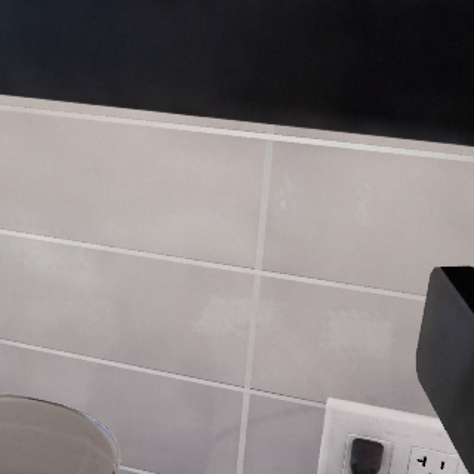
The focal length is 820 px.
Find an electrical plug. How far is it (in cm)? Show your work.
Pixel: (369, 451)
Endpoints: (349, 456), (382, 456)
Size in pixels = 382 - 349 = 33 px
Real size ~ 2.3 cm
Distance from the camera = focal length * real size / size in pixels = 820 * 2.3 / 33 = 57.2 cm
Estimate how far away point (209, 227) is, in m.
0.598
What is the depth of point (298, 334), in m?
0.606
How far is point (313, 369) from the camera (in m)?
0.613
